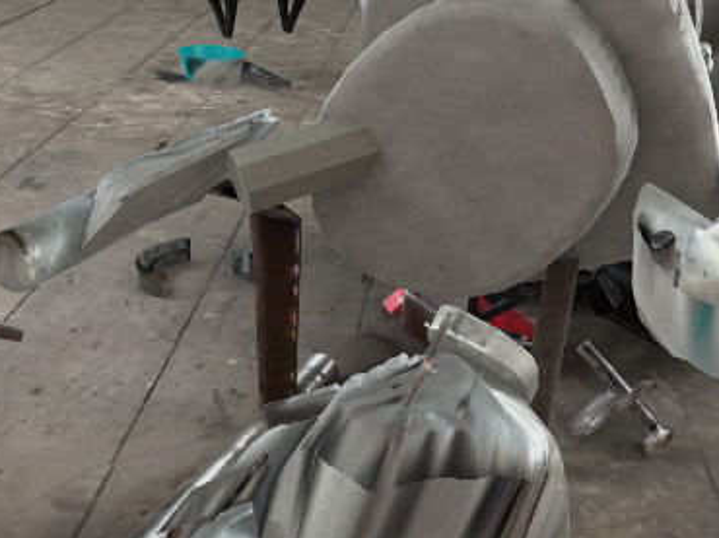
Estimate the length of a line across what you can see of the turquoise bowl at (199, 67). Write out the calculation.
Actual size ≈ 11.3 cm
Edge pixels: (182, 64), (242, 64)
Size in pixels = 242 - 182 = 60 px
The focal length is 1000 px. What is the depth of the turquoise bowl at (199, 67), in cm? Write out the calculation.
Depth = focal length · actual size / size in pixels = 1000 · 11.3 / 60 = 188.3 cm
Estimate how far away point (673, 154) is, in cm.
62.5
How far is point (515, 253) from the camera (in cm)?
62.1
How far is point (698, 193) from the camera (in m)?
0.631
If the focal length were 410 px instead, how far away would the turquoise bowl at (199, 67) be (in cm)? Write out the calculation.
Depth = focal length · actual size / size in pixels = 410 · 11.3 / 60 = 77.2 cm
